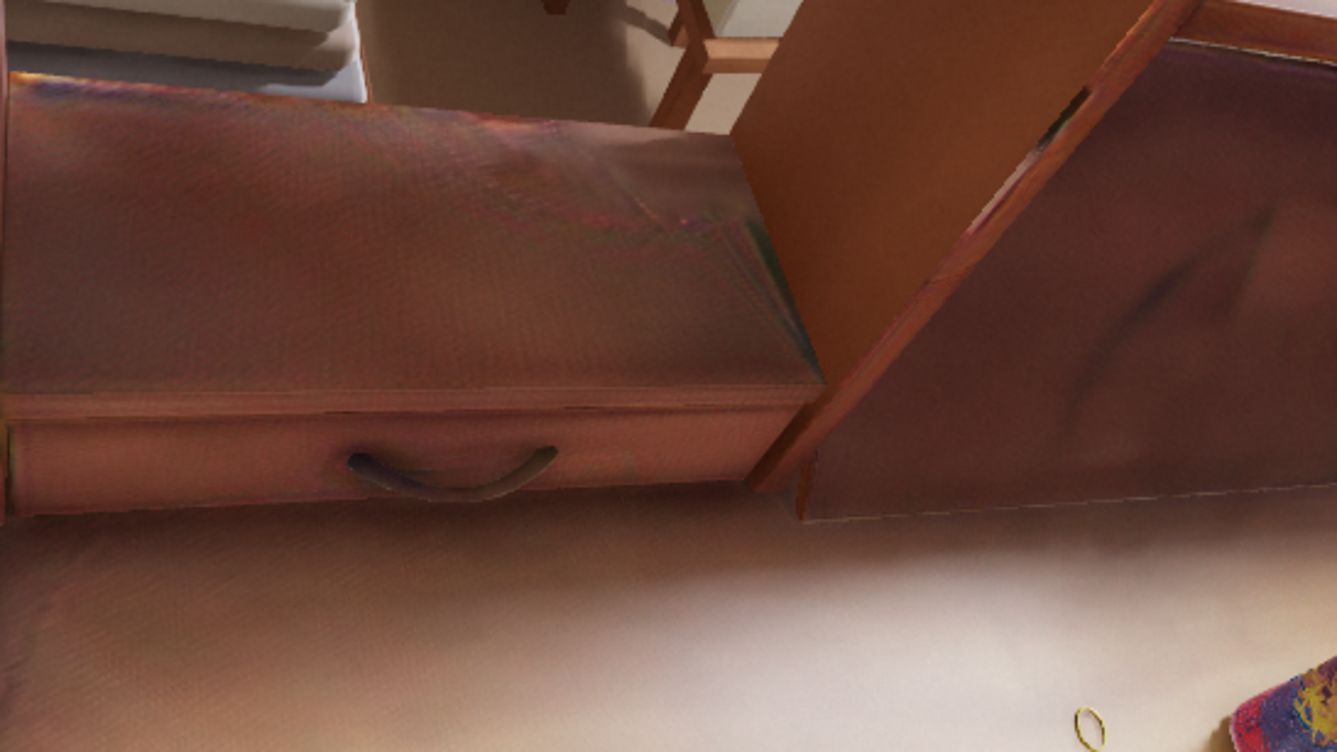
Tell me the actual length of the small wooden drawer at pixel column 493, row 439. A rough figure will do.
26 cm
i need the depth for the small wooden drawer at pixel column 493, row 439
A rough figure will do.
43 cm
